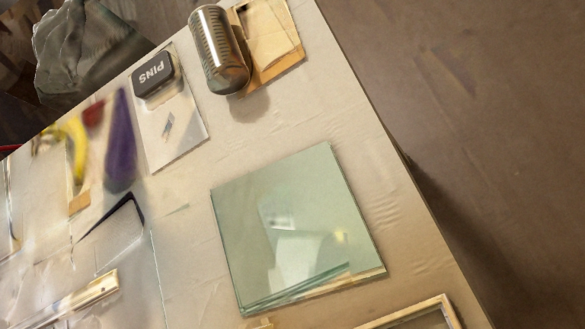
Question: Depth ordering question: the surface at (6,148) in front of the pale rectangular card at (180,113) relative to the camera? Format: JSON
Answer: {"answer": false}

Question: The tan card at (257,17) — depth, in metres? Format: JSON
Answer: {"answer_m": 0.84}

Question: Depth estimate for the black tin at (147,86), please. In metres, please. Format: JSON
Answer: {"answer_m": 0.88}

